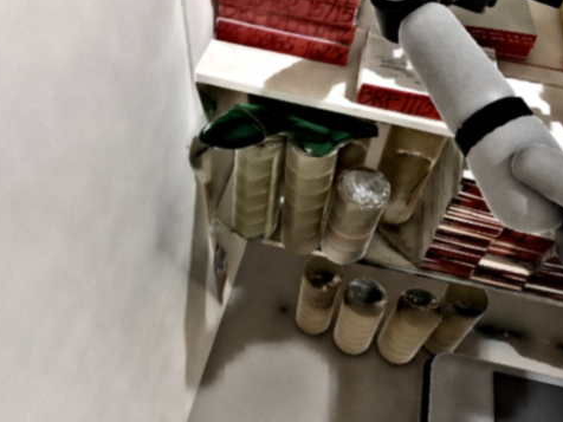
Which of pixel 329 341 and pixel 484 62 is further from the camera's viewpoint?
pixel 329 341

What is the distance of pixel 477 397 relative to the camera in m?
1.15

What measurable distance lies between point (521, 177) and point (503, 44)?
22.49 inches

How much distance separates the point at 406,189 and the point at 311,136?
0.30 metres

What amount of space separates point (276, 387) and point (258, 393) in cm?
5.0

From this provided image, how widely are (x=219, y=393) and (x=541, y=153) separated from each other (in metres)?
1.18

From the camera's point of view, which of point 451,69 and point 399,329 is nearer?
point 451,69

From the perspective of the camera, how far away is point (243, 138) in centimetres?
77.0

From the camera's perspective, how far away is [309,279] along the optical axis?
1236 mm

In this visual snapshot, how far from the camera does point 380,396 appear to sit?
1342 mm

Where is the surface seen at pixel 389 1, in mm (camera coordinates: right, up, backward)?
(99, 191, -441)

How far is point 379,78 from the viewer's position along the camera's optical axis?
0.73 metres

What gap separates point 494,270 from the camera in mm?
990

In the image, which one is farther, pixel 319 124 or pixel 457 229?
pixel 457 229

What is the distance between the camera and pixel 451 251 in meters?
0.98

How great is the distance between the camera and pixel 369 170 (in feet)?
3.03

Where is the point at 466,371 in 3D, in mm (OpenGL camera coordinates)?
(456, -396, -1189)
